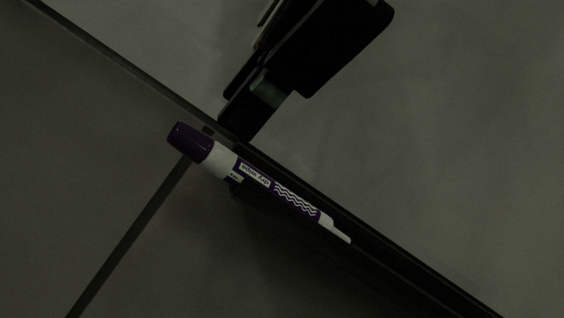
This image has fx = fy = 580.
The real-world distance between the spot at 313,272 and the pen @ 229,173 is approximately 0.150 meters.
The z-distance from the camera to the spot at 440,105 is 0.425 meters.
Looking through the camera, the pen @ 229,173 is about 0.340 meters away.
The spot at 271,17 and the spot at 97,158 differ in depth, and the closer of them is the spot at 271,17.
